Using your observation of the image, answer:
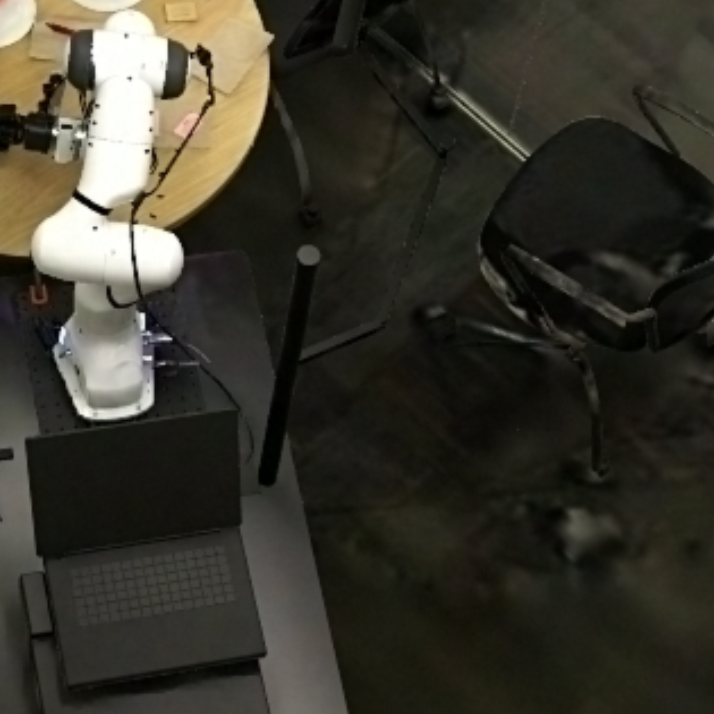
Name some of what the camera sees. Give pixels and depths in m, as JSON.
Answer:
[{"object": "brown paper", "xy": [239, 44], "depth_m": 4.676}, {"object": "laptop", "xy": [130, 495], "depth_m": 3.864}, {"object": "chair", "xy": [676, 243], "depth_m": 4.879}]

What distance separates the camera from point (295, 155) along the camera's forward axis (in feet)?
17.120

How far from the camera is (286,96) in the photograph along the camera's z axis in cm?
550.3

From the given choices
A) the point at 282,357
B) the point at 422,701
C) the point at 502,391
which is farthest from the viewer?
the point at 502,391

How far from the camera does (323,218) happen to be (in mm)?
5312

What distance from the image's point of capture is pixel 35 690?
3924 millimetres

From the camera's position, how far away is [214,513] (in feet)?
12.898

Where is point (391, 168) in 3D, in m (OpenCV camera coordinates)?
(0.080, -0.445, 5.440)

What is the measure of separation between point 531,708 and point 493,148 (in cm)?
140.1

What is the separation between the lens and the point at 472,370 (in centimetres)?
521.2

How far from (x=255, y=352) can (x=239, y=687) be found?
2.298ft

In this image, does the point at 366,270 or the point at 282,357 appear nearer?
the point at 282,357

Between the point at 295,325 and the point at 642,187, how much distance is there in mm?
1517

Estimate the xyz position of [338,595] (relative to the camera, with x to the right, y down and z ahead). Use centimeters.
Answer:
(-3.9, 51.0, 491.9)

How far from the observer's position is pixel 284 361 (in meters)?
3.737

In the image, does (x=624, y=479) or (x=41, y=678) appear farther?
(x=624, y=479)

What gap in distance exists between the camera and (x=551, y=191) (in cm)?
490.6

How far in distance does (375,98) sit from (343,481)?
1.019m
